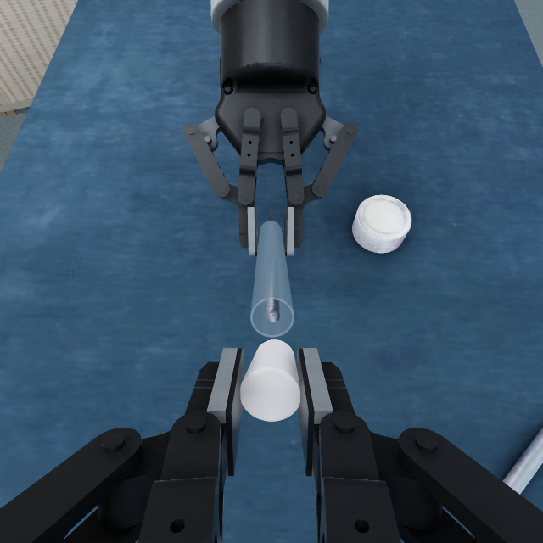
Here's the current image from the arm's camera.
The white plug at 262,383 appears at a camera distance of 127 mm.
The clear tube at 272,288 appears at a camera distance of 192 mm.
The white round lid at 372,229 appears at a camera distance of 408 mm.
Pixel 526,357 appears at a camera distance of 379 mm.
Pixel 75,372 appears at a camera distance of 372 mm.
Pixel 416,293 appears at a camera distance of 409 mm.
